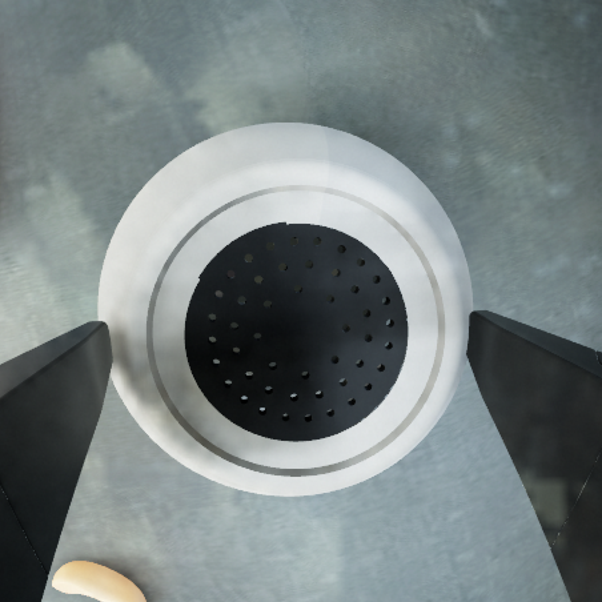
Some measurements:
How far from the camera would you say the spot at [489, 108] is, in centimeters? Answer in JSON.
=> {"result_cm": 23.4}
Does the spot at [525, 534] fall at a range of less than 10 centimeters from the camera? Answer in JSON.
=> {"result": false}
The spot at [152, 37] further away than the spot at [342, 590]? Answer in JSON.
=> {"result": false}
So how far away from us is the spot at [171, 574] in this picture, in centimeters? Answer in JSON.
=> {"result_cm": 24.1}
